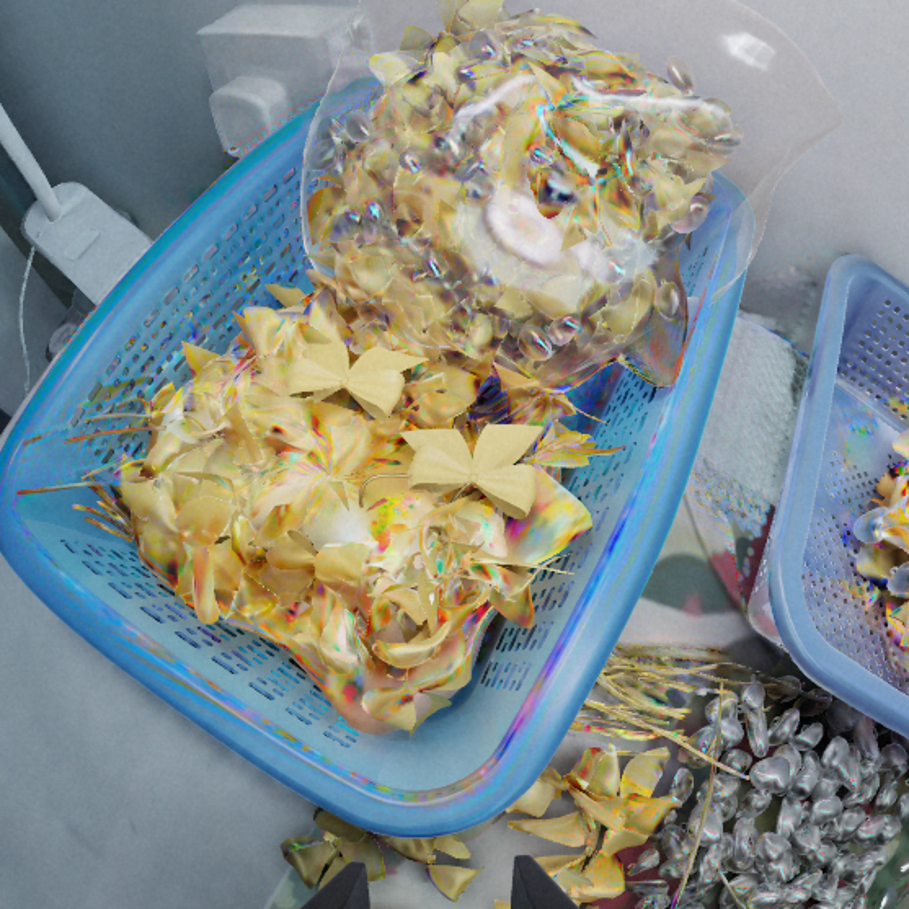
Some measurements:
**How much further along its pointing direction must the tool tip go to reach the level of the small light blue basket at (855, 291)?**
about 5.2 inches

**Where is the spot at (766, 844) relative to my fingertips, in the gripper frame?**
right 4.5 inches, then down 2.2 inches, then forward 2.2 inches

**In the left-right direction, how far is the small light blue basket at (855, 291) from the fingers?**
right 7.6 inches

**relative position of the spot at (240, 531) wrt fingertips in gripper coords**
left 2.3 inches, then up 2.3 inches, then forward 2.7 inches

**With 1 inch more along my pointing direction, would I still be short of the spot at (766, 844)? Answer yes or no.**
yes

